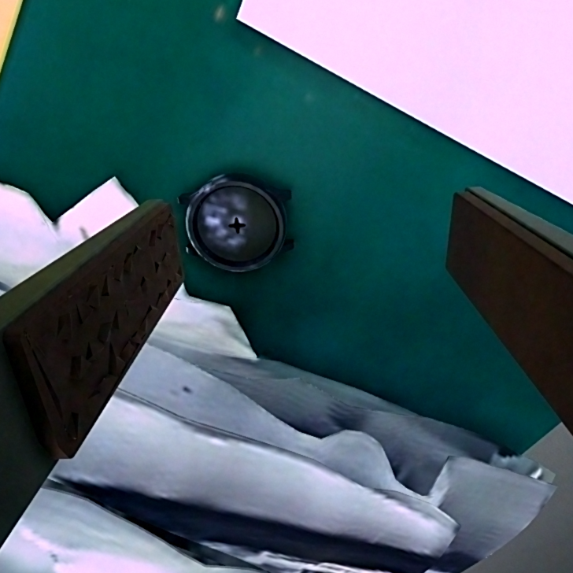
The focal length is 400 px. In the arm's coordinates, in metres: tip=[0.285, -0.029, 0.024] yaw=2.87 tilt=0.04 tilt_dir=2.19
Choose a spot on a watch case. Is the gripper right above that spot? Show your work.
Watch case: at (216, 244)
Going straight down, the gripper lands at: (304, 155)
Error right in the picture ≈ -0.046 m
Error up in the picture ≈ -0.040 m
Picture right, in the arm's axes = (cos(yaw), sin(yaw)) = (cos(2.87), sin(2.87)) = (-0.963, 0.268)
Picture up, in the arm's axes = (-sin(yaw), cos(yaw)) = (-0.268, -0.963)
Move = error right · picture right + error up · picture up = -0.046 · (-0.963, 0.268) + (-0.040) · (-0.268, -0.963) = (0.055, 0.026) m
New position = tip + move = (0.285, -0.029) + (0.055, 0.026) = (0.340, -0.003) m
Distance to move = √(0.055² + 0.026²) = 0.061 m
Lined up (within 0.02 m)? 0.061 ≥ 0.02, so no
